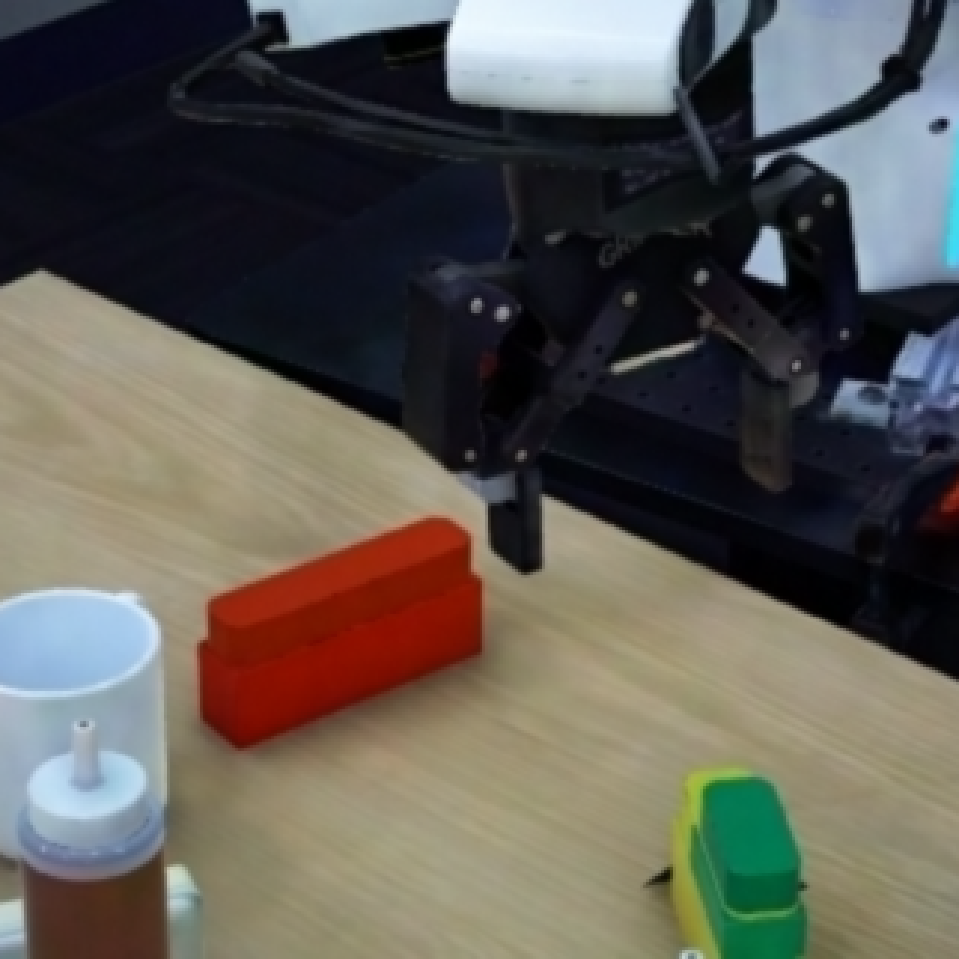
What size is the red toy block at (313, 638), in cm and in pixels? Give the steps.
True size ≈ 12.8 cm
Edges: (199, 684), (474, 574)
Size in the image = sqrt((474 - 199)^2 + (684 - 574)^2) = 296 px
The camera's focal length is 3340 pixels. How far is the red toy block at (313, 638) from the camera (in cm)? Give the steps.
Depth = focal length * true size / size in the image = 3340 * 12.8 / 296 = 144.4 cm
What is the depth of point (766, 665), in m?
1.466
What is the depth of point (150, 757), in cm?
131.0
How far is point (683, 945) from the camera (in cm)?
129.1
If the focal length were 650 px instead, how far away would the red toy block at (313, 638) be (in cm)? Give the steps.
Depth = focal length * true size / size in the image = 650 * 12.8 / 296 = 28.1 cm
